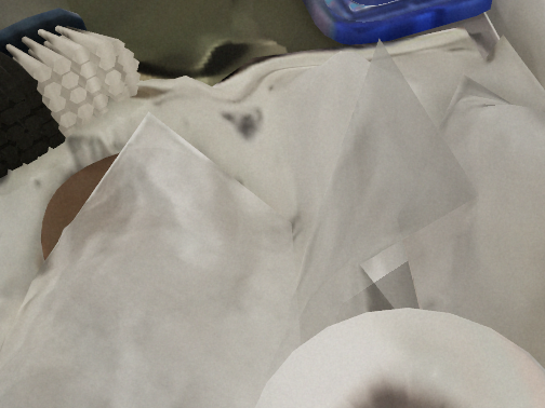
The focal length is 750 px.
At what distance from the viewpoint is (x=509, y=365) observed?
0.147 m

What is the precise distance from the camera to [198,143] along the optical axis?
407mm

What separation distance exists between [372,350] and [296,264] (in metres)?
0.216

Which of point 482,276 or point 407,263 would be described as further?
point 407,263

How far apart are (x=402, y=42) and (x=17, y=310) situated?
26.2cm

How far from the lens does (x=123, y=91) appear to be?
0.417 m

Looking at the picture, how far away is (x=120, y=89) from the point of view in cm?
41.5

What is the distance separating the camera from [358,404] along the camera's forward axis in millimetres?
144

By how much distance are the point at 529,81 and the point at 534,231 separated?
0.440 ft

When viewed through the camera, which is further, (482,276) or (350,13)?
(350,13)

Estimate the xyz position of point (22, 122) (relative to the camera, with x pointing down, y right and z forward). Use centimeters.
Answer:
(-4.2, -12.8, 39.0)

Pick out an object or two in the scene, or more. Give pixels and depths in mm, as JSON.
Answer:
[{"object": "white crumpled plastic bag", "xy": [416, 186], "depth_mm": 319}, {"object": "blue handled brush", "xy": [9, 103], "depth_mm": 384}]

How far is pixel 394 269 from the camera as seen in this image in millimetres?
341

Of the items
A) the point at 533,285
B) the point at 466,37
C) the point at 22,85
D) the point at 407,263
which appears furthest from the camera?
the point at 466,37

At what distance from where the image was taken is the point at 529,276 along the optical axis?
28.8 centimetres

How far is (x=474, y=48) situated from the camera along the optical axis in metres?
0.430

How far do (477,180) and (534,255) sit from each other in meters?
0.047

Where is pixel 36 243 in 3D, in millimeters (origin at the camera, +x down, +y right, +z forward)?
(20, -119, 380)
